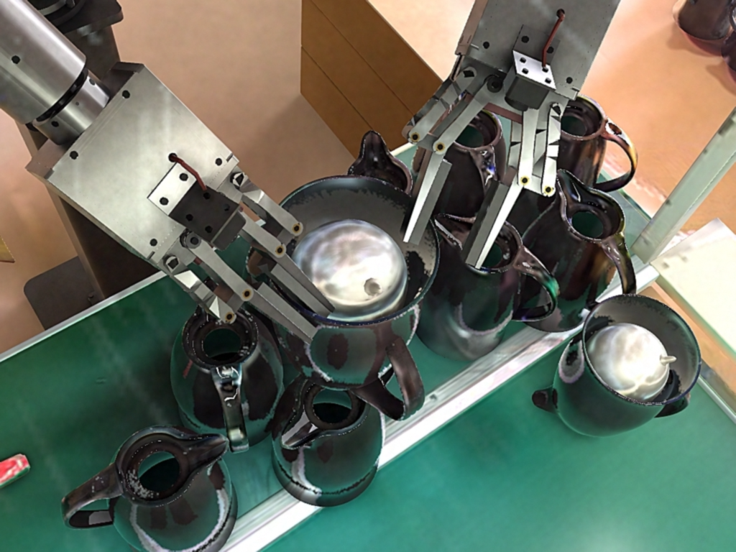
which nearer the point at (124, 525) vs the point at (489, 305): The point at (124, 525).
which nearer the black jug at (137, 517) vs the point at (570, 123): The black jug at (137, 517).
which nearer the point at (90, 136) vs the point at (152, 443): The point at (90, 136).
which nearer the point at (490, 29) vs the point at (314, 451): The point at (490, 29).
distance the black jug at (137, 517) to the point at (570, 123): 745 mm.
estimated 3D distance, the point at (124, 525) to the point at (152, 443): 79 mm.
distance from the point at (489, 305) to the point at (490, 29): 444 mm.
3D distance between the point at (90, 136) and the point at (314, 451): 450 mm.
